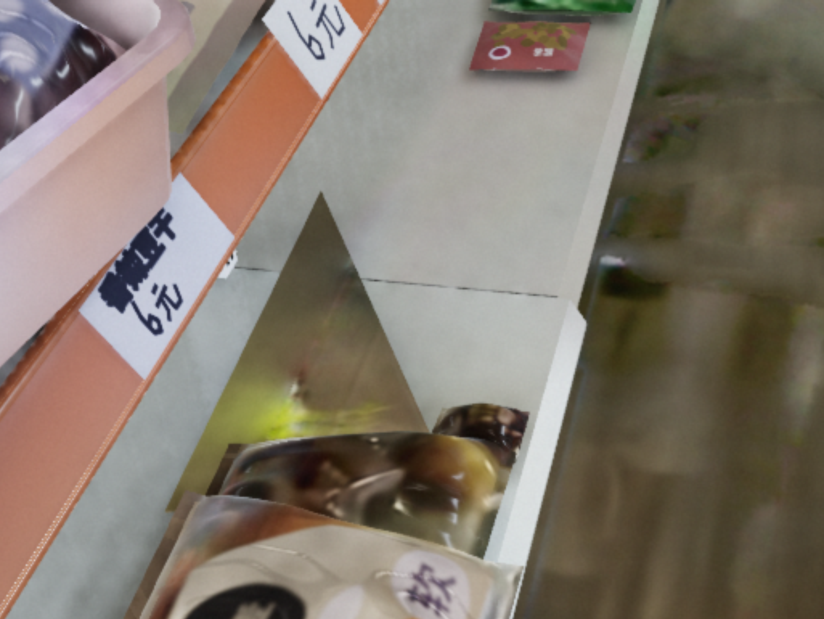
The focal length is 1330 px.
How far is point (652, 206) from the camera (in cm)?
160.2
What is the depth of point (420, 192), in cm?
143.2
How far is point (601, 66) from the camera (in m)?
1.646
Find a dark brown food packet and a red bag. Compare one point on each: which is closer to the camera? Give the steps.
Dark brown food packet: at (481, 420), depth ≈ 108.7 cm
Red bag: at (527, 55), depth ≈ 162.2 cm
Comparison: 108.7 < 162.2
Answer: dark brown food packet
